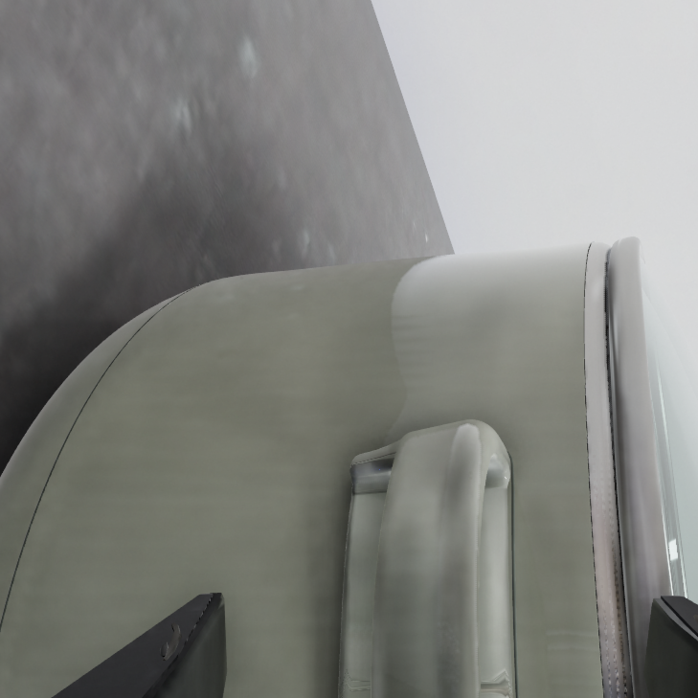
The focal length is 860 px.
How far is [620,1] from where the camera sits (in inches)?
20.09

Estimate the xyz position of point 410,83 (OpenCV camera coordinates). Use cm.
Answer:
(4.1, -17.6, 57.2)

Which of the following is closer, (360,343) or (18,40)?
(360,343)

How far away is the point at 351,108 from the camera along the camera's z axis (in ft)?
1.539

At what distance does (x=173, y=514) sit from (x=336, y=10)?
0.384 m

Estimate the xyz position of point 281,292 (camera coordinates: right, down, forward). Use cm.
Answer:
(-1.5, -1.3, 19.2)

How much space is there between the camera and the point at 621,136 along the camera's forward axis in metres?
0.576

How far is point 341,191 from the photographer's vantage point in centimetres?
43.7

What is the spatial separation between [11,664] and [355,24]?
16.97 inches

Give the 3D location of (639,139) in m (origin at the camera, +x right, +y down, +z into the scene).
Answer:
(0.195, -0.141, 0.575)

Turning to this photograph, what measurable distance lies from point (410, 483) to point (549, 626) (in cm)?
3.4

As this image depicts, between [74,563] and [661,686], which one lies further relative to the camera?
[74,563]

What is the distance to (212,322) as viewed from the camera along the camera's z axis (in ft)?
0.604

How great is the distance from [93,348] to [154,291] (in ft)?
0.121

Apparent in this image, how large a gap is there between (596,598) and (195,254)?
0.674ft

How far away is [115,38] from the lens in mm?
262

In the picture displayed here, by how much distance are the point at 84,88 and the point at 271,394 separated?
13.5cm

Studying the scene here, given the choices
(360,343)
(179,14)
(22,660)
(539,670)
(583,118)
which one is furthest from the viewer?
(583,118)

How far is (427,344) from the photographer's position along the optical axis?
15.6cm

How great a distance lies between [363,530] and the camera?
129mm

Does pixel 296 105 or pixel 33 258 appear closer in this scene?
pixel 33 258

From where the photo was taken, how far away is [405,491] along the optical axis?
9.9 cm

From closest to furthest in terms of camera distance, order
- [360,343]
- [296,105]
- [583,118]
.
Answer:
[360,343] → [296,105] → [583,118]
